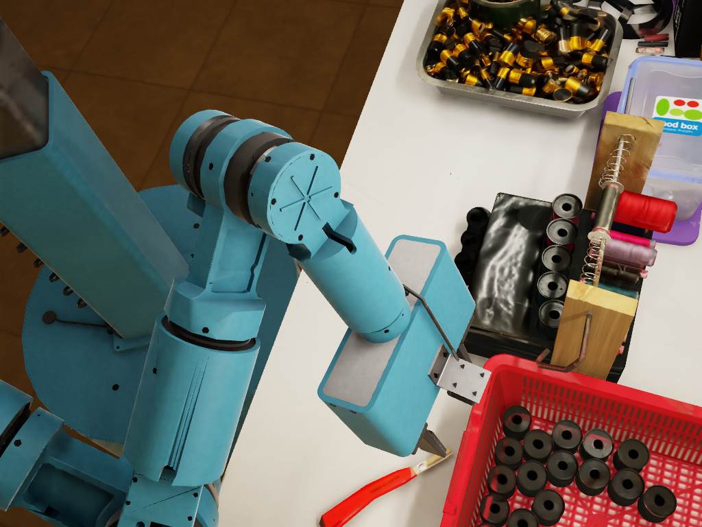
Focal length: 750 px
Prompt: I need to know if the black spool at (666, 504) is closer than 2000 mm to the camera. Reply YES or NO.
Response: YES

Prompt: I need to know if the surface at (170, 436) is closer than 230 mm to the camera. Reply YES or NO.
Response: NO

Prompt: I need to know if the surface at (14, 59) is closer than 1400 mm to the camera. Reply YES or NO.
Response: YES

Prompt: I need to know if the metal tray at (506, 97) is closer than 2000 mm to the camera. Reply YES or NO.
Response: YES

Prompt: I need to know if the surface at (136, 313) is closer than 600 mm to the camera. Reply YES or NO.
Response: NO

